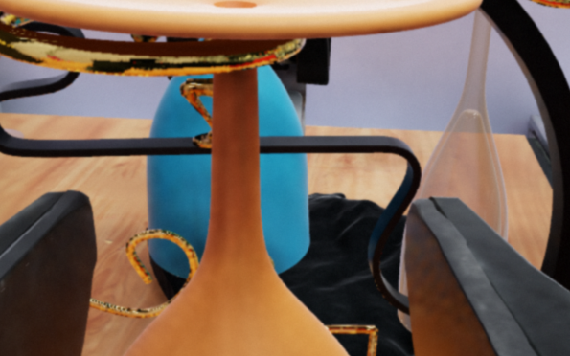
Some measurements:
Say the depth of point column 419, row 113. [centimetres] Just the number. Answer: 88.7
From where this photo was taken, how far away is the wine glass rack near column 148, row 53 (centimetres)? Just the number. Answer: 8.4
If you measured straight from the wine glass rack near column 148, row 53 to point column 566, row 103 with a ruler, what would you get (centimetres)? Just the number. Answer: 17.8
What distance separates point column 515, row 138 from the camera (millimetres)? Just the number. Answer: 789
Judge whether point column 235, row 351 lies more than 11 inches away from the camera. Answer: no
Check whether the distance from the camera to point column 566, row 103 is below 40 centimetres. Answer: yes
